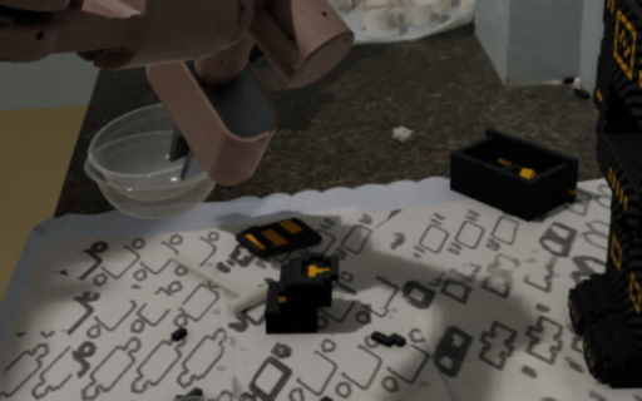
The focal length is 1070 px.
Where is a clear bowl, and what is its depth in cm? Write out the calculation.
Pixel: (133, 204)
Edges: (99, 187), (204, 200)
Apparent span = √((204 − 99)² + (200 − 187)²) = 106 px
Actual span ≈ 11.0 cm
Distance from the camera = focal length × actual span / apparent span = 1070 × 11.0 / 106 = 111.0 cm
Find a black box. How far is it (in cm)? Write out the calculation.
Pixel: (526, 202)
Edges: (450, 154), (575, 198)
Apparent span = √((575 − 450)² + (198 − 154)²) = 133 px
Actual span ≈ 14.0 cm
Distance from the camera = focal length × actual span / apparent span = 1070 × 14.0 / 133 = 112.6 cm
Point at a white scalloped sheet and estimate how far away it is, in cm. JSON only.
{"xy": [275, 203], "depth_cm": 116.1}
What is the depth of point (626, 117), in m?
0.86
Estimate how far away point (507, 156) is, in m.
1.18
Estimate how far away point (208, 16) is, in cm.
65.3
